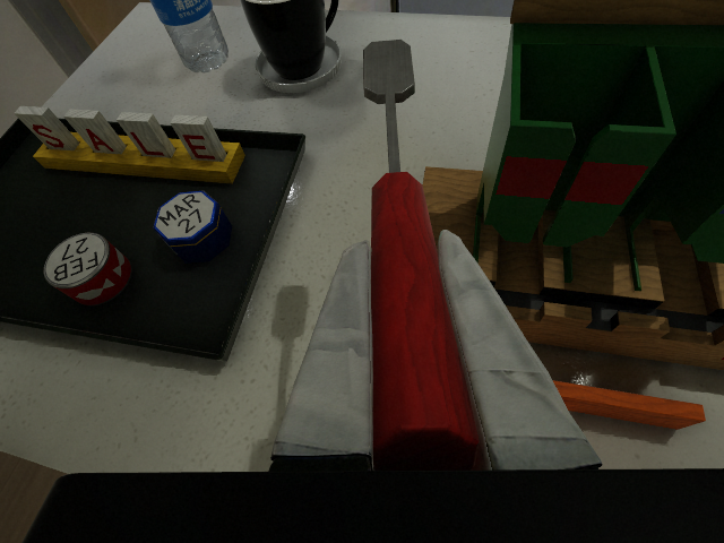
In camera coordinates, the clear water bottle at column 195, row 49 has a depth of 492 mm.
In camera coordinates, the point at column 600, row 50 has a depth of 202 mm.
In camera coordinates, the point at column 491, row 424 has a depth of 67 mm.
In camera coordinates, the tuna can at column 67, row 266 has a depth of 335 mm.
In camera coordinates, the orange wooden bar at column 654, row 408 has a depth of 249 mm.
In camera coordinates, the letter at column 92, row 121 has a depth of 394 mm.
